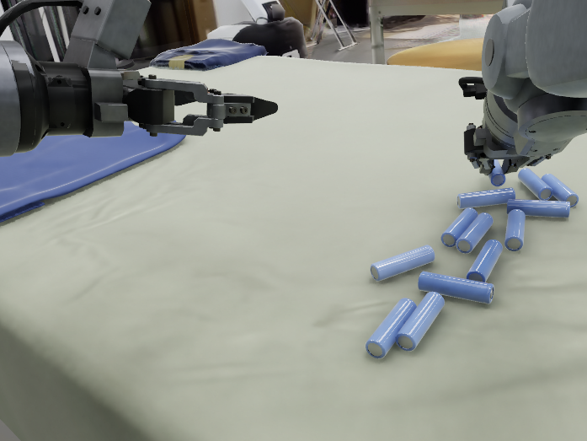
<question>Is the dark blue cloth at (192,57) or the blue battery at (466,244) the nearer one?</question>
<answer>the blue battery</answer>
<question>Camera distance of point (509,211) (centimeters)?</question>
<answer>62.5 cm</answer>
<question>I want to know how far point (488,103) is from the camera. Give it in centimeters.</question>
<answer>49.1 cm</answer>
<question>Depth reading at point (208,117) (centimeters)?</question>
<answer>42.1 cm</answer>
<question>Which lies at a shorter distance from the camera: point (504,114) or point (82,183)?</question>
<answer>point (504,114)</answer>
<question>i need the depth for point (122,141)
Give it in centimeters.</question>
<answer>105.7 cm</answer>
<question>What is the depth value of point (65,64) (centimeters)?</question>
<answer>40.3 cm</answer>
